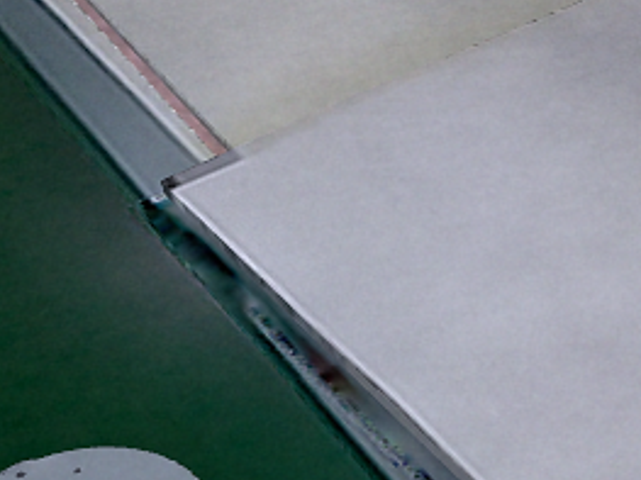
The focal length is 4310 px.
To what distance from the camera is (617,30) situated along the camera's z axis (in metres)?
1.108

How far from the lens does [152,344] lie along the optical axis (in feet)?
3.464

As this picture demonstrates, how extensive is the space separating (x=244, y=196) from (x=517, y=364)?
4.17 inches

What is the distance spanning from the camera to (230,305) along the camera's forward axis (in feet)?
3.479

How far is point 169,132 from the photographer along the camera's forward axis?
112.3cm

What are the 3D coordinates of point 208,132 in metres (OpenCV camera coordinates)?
(-0.029, -0.028, 1.123)

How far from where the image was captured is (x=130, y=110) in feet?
3.723

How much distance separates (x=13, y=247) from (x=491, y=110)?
0.126 m

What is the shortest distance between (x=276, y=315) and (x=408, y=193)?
4.6 cm

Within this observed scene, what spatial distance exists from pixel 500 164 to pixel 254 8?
11.7 cm

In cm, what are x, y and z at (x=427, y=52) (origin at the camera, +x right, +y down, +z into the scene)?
(2.8, -4.9, 112.6)

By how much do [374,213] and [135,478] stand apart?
0.124 meters

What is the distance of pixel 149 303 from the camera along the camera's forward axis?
3.508 ft

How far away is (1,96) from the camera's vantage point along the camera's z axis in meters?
1.154

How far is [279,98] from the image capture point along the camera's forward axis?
1123 millimetres

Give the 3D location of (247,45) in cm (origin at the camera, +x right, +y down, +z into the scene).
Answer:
(-1.9, -5.2, 114.6)

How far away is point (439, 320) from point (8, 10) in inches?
8.35

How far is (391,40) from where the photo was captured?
113.4cm
